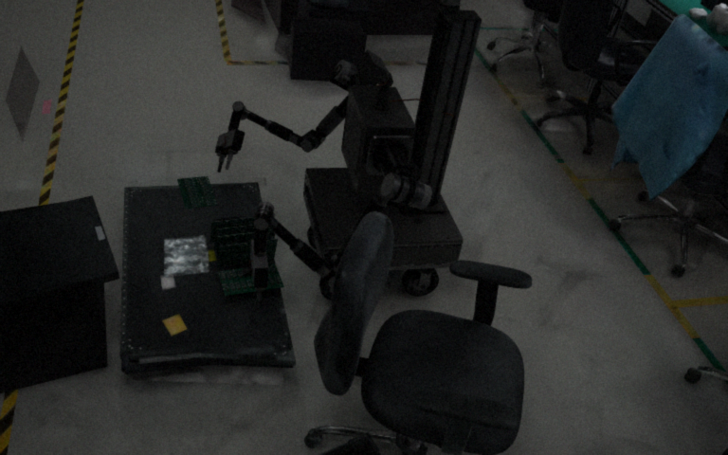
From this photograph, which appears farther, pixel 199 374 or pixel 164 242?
pixel 164 242

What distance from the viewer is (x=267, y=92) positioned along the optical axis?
4254mm

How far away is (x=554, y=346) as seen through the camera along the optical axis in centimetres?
290.0

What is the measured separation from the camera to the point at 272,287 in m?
2.67

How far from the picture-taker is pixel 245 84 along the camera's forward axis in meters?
4.29

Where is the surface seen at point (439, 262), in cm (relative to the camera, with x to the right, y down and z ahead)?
(29.3, 13.5, 280.1)

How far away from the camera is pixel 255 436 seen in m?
2.39

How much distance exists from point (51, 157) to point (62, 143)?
5.24 inches

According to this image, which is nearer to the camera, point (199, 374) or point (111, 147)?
point (199, 374)

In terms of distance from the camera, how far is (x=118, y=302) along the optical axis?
9.132 feet

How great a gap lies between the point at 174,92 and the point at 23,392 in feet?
7.09

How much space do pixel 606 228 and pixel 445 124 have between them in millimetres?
1362

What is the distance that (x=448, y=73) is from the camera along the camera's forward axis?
249.1 cm

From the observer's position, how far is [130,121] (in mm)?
3809

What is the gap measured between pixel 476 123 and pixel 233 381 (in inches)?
93.49

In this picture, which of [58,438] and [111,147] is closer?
[58,438]

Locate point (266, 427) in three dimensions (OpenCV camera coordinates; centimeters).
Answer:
(-32.8, 67.3, 242.6)
